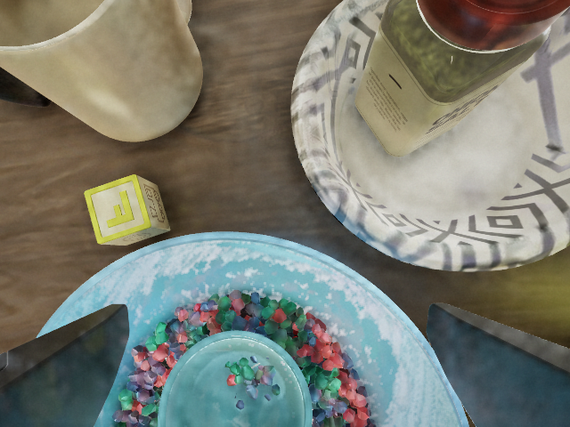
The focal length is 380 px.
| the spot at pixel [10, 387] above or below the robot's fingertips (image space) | below |
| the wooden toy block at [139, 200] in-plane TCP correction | left 0.064m, up 0.018m |
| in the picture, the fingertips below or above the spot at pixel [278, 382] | above |
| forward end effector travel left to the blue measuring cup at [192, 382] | 0.055m |
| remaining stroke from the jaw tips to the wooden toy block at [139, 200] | 0.086m |
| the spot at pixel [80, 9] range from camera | 0.203m |
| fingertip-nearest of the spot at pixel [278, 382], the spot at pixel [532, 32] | the spot at pixel [278, 382] |
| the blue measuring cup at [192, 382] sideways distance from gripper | left 0.036m |
